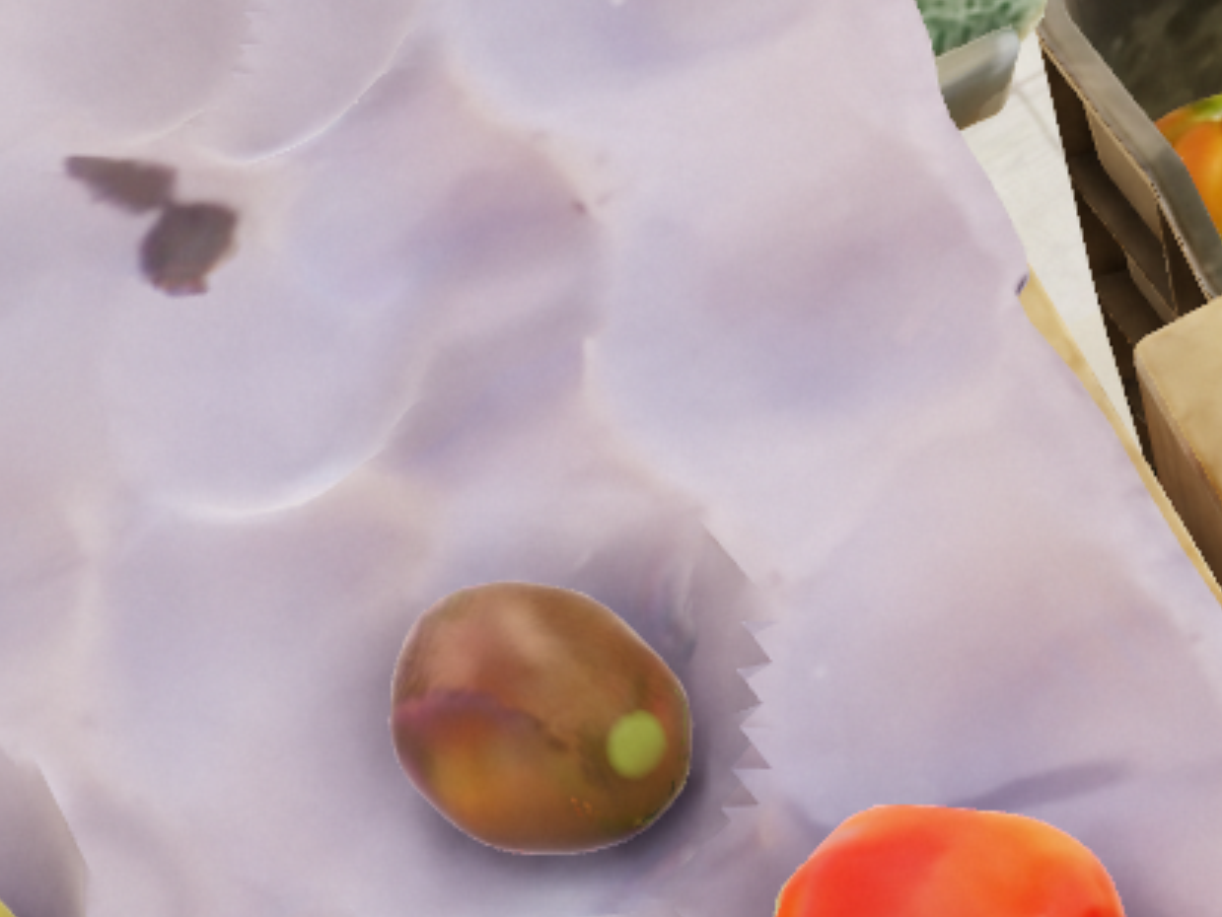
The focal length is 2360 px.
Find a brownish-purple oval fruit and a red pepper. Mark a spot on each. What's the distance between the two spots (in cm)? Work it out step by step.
Brownish-purple oval fruit: pixel (560, 723), depth ≈ 33.9 cm
Red pepper: pixel (903, 877), depth ≈ 30.4 cm
Offset in the image plane ≈ 4.6 cm
Depth offset = 33.9 - 30.4 = 3.5 cm
Total distance = sqrt(offset in the image plane^2 + depth offset^2) = sqrt(4.6^2 + 3.5^2) = 5.8 cm
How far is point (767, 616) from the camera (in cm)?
35.0
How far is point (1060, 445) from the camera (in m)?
0.34
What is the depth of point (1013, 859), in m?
0.30
